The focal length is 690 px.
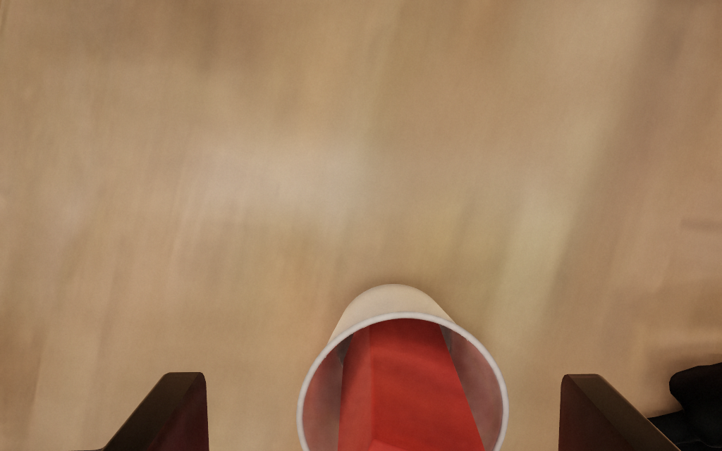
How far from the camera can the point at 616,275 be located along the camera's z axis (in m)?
0.34

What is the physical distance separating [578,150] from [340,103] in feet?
0.38

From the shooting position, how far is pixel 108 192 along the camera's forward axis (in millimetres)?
333

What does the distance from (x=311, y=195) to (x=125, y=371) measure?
131 millimetres

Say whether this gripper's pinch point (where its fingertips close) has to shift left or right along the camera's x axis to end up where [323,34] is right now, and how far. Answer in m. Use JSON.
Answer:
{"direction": "left", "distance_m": 0.021}

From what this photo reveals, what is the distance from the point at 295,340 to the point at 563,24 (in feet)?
0.65

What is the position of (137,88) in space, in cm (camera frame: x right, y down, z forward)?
(-10.6, -6.5, 32.5)

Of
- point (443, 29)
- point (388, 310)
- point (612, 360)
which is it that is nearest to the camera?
point (388, 310)

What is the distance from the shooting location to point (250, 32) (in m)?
0.32

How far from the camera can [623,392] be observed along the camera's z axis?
34.8 centimetres

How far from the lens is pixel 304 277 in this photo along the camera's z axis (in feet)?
1.11

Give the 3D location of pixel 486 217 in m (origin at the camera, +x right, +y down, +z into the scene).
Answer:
(0.061, -0.004, 0.334)

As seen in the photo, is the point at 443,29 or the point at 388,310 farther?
the point at 443,29

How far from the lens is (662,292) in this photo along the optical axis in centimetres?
33.9

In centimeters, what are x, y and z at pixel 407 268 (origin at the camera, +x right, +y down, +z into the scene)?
(2.3, 2.1, 33.8)

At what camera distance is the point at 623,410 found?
0.336 feet

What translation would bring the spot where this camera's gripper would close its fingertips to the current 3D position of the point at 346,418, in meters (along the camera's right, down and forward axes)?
(-0.009, 0.037, 0.126)

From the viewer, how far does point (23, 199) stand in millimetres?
334

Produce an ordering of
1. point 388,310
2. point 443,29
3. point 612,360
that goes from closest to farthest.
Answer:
point 388,310
point 443,29
point 612,360

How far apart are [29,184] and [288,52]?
5.55 inches

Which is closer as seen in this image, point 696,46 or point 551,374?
point 696,46

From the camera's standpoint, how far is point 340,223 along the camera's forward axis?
33.5 centimetres

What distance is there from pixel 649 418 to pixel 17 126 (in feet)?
1.11

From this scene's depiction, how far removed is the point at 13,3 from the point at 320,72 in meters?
0.15

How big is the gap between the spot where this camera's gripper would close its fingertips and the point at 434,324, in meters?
0.20

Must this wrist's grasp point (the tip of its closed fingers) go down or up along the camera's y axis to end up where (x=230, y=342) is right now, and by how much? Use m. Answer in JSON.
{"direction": "down", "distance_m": 0.024}

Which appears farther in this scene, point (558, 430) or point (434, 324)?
point (558, 430)
